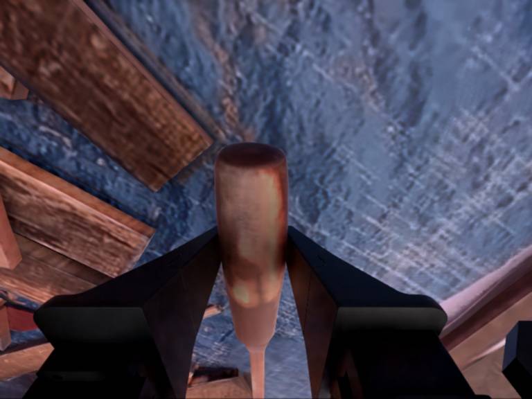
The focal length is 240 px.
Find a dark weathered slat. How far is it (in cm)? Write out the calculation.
Position in the image: (156, 145)
Endpoints: (61, 117), (128, 49)
Apparent span = √((128 - 61)² + (117 - 49)²) = 95 px
Actual span ≈ 5.0 cm
Distance from the camera = focal length · actual span / apparent span = 240 · 5.0 / 95 = 12.6 cm
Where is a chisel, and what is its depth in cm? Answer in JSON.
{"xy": [255, 268], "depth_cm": 10.7}
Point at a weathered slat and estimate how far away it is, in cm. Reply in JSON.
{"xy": [57, 218], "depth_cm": 16.3}
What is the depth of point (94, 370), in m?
0.060
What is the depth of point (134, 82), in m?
0.115
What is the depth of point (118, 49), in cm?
10.9
